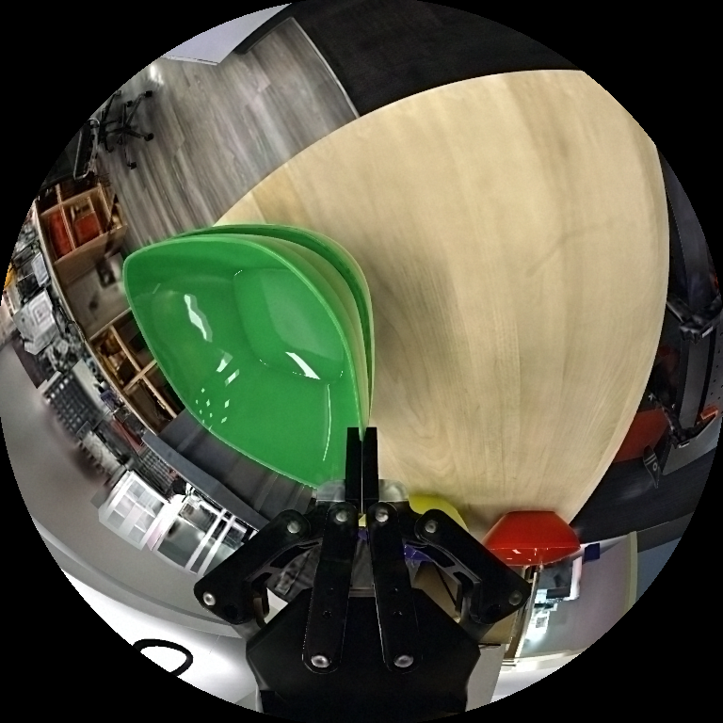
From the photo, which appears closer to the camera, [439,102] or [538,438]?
[439,102]

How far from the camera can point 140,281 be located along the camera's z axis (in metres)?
0.130

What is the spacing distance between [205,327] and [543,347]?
292mm

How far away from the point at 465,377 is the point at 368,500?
0.524 feet

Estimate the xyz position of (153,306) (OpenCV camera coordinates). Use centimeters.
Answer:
(-16.8, -4.5, 15.2)

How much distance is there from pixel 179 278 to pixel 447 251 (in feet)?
0.667

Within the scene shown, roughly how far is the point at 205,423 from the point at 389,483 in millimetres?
214

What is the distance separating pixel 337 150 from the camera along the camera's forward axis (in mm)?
131

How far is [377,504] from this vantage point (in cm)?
8.5

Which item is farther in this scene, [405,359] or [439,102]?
[405,359]

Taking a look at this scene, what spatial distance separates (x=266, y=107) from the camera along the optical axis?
68.3 cm

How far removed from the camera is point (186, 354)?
19.6 cm

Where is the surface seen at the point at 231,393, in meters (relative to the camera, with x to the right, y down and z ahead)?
(-0.135, 0.033, 0.236)

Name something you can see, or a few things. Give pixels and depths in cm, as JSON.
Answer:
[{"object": "red bowl", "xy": [516, 544], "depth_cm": 26.5}, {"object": "green bowl", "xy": [206, 298], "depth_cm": 18.4}]

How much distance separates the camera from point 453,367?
0.213 meters

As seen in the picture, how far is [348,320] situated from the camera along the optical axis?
8.1cm

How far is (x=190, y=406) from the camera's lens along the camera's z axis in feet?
0.698

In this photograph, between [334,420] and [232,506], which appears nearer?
[334,420]
